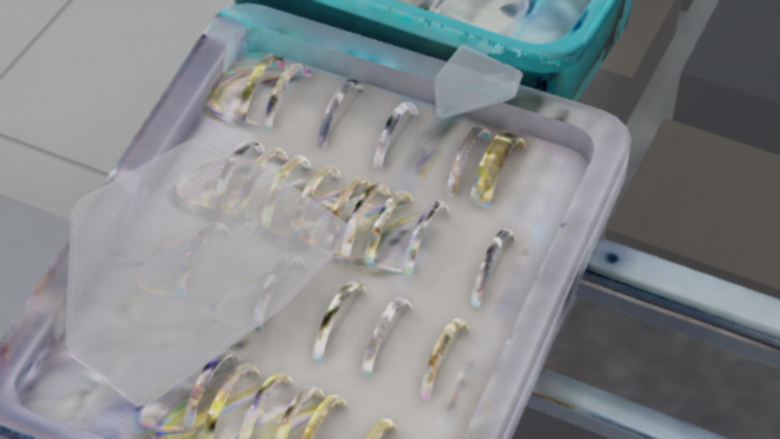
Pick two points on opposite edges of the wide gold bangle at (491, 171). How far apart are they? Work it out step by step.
Actual size ≈ 5.7 cm
Opposite edges: (473, 202), (514, 134)
Size in the image = √((514 − 473)² + (202 − 134)²) = 79 px
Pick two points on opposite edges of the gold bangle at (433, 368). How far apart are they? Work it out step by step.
Actual size ≈ 5.7 cm
Opposite edges: (419, 396), (460, 319)
Size in the image = √((460 − 419)² + (396 − 319)²) = 87 px
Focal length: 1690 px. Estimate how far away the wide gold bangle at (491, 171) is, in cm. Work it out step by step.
Distance = focal length × actual size ÷ size in the image = 1690 × 5.7 ÷ 79 = 121.9 cm
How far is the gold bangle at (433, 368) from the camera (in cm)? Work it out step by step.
Distance = focal length × actual size ÷ size in the image = 1690 × 5.7 ÷ 87 = 110.7 cm
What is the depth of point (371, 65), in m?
1.23
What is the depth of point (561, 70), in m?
1.19
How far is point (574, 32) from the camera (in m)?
1.19
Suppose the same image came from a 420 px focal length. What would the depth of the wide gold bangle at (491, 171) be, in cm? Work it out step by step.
Distance = focal length × actual size ÷ size in the image = 420 × 5.7 ÷ 79 = 30.3 cm
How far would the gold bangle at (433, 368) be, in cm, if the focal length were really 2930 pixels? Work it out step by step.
Distance = focal length × actual size ÷ size in the image = 2930 × 5.7 ÷ 87 = 192.0 cm
